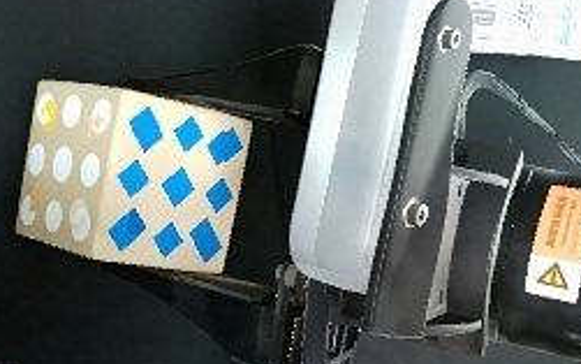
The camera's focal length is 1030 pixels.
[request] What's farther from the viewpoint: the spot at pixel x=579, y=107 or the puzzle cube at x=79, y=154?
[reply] the spot at pixel x=579, y=107
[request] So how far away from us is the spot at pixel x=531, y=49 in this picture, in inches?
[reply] about 18.1 in
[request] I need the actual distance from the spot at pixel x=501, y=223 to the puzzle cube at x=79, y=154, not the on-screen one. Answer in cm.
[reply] about 14.0 cm
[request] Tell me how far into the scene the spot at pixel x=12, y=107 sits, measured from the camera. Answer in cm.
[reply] about 36.8 cm
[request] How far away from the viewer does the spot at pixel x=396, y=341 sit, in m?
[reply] about 0.525 m
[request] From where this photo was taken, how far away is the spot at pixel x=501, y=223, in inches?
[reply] about 11.8 in
